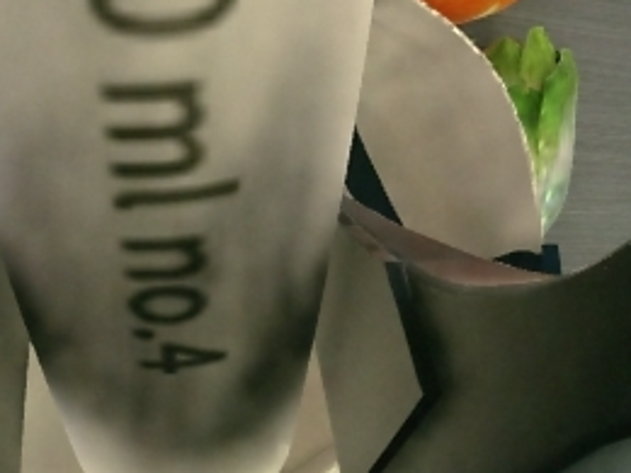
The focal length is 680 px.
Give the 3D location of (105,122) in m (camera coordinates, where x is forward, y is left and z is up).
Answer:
(0.066, 0.021, 0.011)

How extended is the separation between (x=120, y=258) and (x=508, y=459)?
0.165 ft

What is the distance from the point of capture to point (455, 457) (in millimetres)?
78

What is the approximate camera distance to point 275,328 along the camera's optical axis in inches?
4.15

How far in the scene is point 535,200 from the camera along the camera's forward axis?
277 millimetres

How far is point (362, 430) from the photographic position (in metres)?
0.11

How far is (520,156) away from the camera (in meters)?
0.28

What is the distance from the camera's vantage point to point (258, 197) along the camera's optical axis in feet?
0.26

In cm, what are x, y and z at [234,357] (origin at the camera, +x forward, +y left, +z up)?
(10.4, 1.2, -1.9)

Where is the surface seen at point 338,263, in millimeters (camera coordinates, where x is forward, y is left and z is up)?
(115, -4, -4)

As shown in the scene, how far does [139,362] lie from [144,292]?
0.70 inches

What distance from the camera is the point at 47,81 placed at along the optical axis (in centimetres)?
6.2

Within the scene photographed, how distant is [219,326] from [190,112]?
38mm

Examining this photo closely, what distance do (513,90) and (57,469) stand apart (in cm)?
37.0

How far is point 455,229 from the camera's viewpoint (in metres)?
0.36

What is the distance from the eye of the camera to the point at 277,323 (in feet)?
0.34

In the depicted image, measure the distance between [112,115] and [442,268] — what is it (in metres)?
0.05
